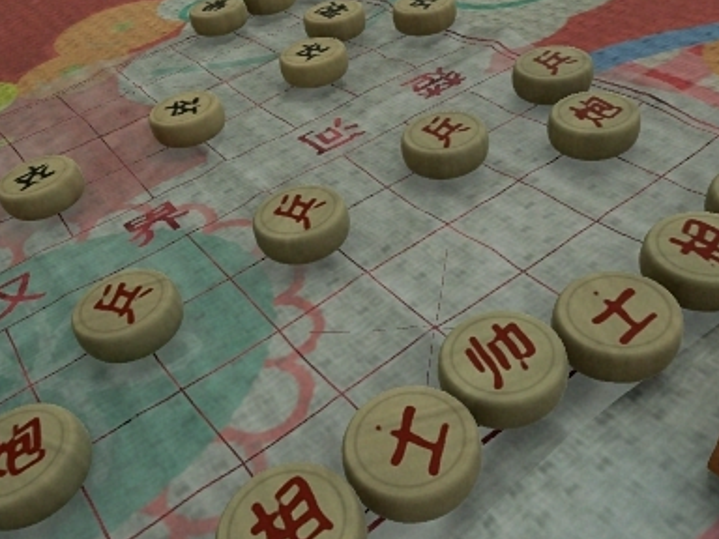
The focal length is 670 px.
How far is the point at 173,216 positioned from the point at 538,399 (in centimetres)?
14.2

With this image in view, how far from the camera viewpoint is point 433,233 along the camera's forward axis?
0.197 meters

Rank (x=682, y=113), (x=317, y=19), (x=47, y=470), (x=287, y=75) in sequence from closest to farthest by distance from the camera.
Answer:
(x=47, y=470)
(x=682, y=113)
(x=287, y=75)
(x=317, y=19)

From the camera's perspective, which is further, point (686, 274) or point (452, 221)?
point (452, 221)

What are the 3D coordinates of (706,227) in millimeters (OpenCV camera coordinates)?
(86, -10, 163)

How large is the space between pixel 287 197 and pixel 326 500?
103 mm

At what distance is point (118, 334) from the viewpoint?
0.171 meters

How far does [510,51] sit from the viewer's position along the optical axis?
276mm

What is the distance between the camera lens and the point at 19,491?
0.459 feet

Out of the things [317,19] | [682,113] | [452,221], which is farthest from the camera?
[317,19]

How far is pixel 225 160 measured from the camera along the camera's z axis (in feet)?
0.814

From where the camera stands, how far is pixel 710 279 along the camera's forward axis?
0.150 metres

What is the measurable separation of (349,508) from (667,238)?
10.1 cm

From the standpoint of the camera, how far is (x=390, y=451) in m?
0.131

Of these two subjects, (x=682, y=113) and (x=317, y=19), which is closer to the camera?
(x=682, y=113)

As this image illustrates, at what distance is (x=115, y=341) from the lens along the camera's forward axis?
171 mm

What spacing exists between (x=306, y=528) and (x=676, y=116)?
18.1cm

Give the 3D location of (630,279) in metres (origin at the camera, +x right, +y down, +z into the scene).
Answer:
(0.063, 0.002, 0.154)

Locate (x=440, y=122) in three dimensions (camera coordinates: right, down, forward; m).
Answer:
(0.027, -0.048, 0.221)

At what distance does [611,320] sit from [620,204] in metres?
0.059

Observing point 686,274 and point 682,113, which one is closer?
point 686,274

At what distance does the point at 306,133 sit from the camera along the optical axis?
0.254 m

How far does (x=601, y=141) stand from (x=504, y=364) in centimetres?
9.4
